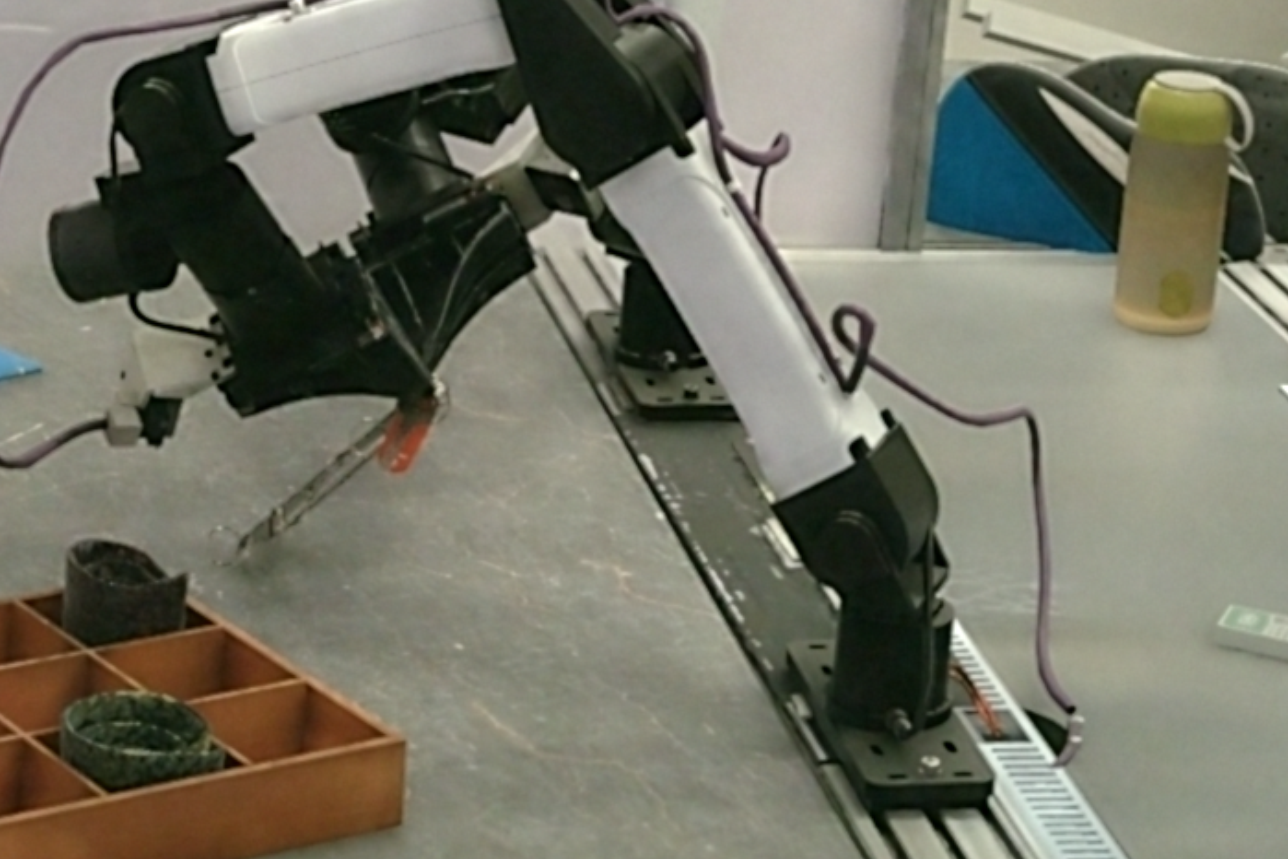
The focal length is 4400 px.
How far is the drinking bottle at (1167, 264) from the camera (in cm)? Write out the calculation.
Physical size ≈ 13.8 cm
Edge pixels: (1160, 335), (1181, 143)
Size in pixels = sqrt((1181 - 1160)^2 + (335 - 143)^2) = 193 px
Distance = focal length * physical size / size in pixels = 4400 * 13.8 / 193 = 314.6 cm
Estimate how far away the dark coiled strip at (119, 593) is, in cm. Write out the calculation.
Physical size ≈ 6.8 cm
Edge pixels: (64, 592), (185, 596)
Size in pixels = sqrt((185 - 64)^2 + (596 - 592)^2) = 121 px
Distance = focal length * physical size / size in pixels = 4400 * 6.8 / 121 = 247.3 cm
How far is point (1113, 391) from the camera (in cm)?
297.9
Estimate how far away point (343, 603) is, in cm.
253.5
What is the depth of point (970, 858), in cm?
224.5
